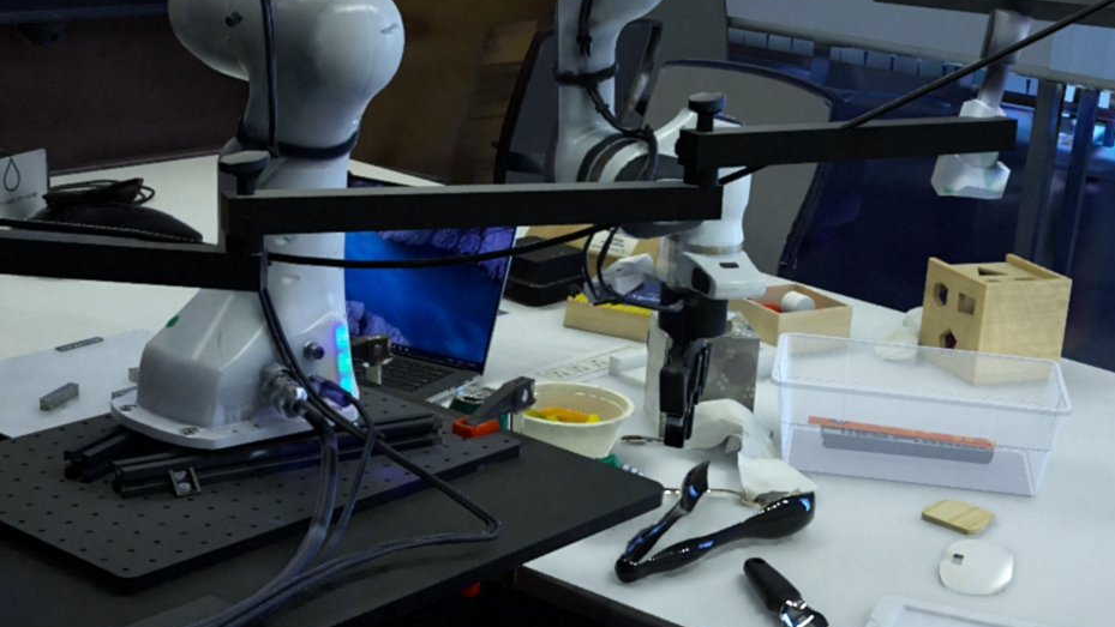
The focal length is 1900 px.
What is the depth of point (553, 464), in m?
1.743
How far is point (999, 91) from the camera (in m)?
1.159
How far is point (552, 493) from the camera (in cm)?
167.5
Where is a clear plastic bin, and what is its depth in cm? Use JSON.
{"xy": [917, 404], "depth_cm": 211.9}
